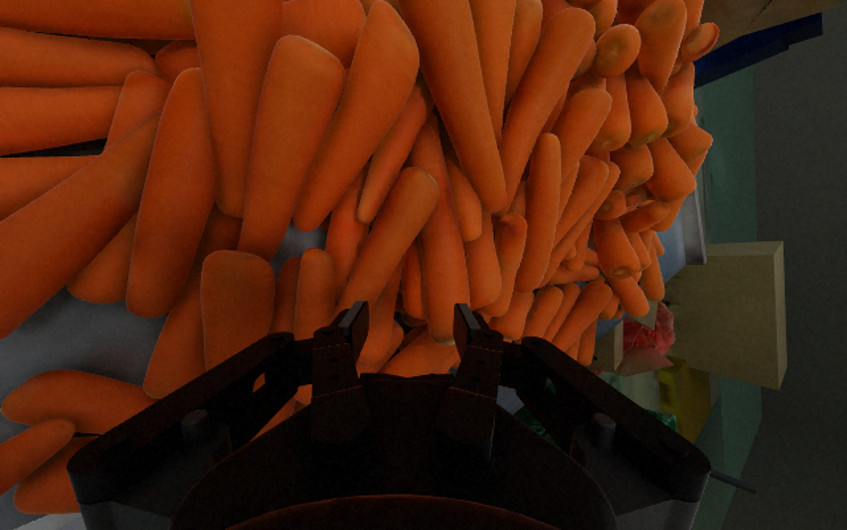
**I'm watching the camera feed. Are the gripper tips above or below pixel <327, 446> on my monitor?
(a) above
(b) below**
(a)

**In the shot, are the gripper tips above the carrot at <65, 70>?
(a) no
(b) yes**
(a)

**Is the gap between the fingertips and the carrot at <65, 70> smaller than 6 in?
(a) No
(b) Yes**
(a)

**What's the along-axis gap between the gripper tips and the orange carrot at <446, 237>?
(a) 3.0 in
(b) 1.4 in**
(a)

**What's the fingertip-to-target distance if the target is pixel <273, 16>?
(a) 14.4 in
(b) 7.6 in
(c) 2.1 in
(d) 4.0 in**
(b)

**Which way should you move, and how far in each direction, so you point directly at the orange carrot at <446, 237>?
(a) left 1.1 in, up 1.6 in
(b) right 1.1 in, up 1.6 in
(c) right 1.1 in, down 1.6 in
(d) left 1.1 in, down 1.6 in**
(b)

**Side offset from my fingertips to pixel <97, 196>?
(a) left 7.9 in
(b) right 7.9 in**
(a)

